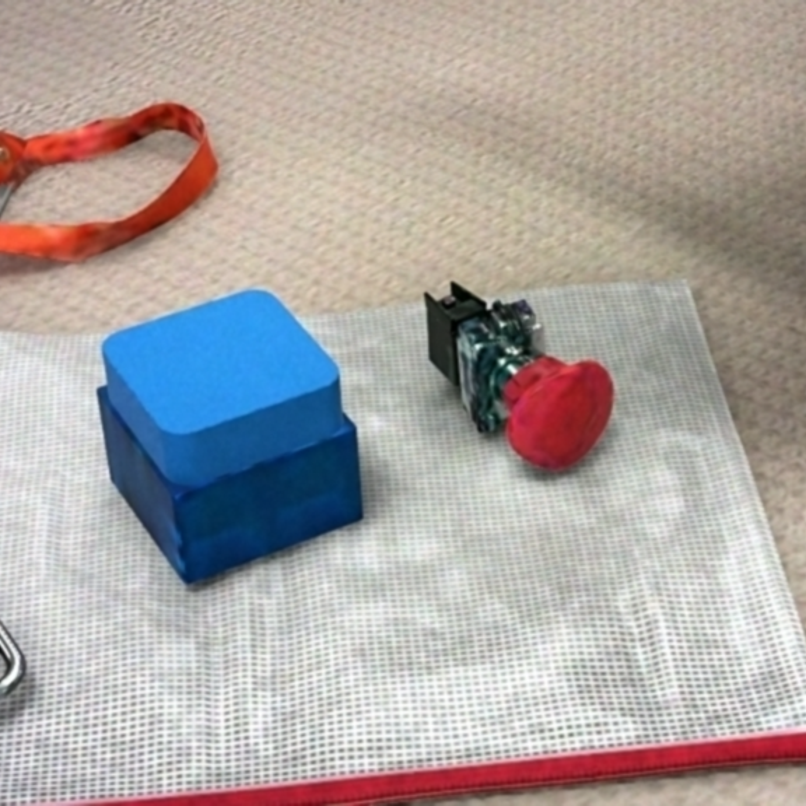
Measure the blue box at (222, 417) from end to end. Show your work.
Physical size ≈ 8.2 cm
Endpoints: (188, 309), (267, 555)
Size in the image = sqrt((267 - 188)^2 + (555 - 309)^2) = 258 px
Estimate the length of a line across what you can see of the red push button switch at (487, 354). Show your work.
Physical size ≈ 7.8 cm
Endpoints: (425, 302), (595, 444)
Size in the image = sqrt((595 - 425)^2 + (444 - 302)^2) = 222 px
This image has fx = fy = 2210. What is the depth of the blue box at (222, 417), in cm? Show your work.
Distance from the camera = focal length * physical size / size in the image = 2210 * 8.2 / 258 = 70.2 cm
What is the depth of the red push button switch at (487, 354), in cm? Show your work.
Distance from the camera = focal length * physical size / size in the image = 2210 * 7.8 / 222 = 77.6 cm
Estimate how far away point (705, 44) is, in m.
0.983
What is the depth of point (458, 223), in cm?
86.6
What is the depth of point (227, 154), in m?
0.910
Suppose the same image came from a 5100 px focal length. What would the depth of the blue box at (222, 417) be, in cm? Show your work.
Distance from the camera = focal length * physical size / size in the image = 5100 * 8.2 / 258 = 162.1 cm
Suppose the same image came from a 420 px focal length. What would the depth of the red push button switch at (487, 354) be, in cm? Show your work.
Distance from the camera = focal length * physical size / size in the image = 420 * 7.8 / 222 = 14.8 cm
